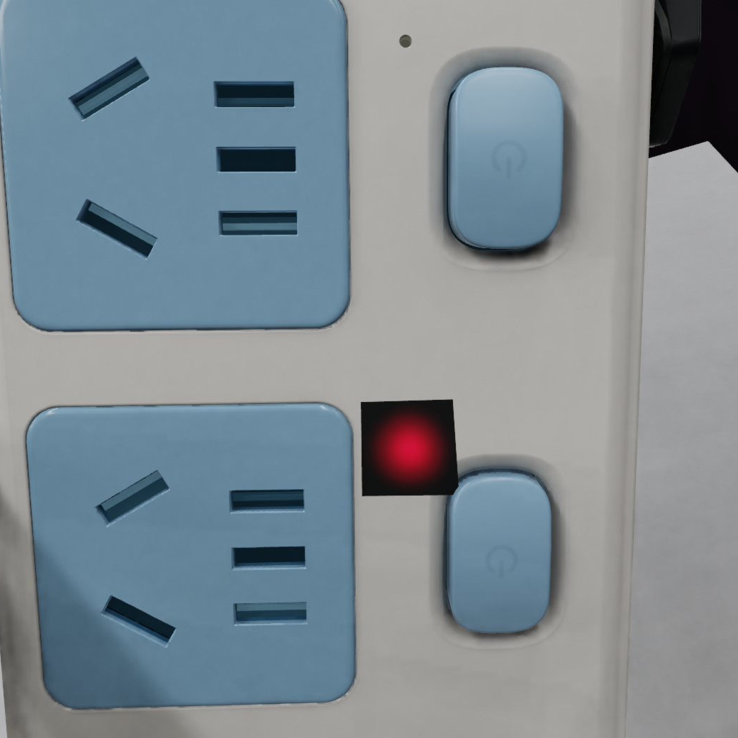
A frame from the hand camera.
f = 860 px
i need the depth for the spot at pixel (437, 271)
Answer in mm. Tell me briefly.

The estimated depth of the spot at pixel (437, 271) from the camera is 89 millimeters.

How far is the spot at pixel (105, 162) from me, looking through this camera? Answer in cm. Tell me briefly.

The z-distance from the camera to the spot at pixel (105, 162) is 8.7 centimeters.

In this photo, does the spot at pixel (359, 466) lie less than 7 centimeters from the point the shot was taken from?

no

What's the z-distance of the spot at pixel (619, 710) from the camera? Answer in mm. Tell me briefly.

The camera sees the spot at pixel (619, 710) at a depth of 98 millimeters.

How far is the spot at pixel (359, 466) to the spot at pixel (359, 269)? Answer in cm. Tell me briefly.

distance from the spot at pixel (359, 466) to the spot at pixel (359, 269) is roughly 2.1 centimeters

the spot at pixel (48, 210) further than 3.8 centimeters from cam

yes

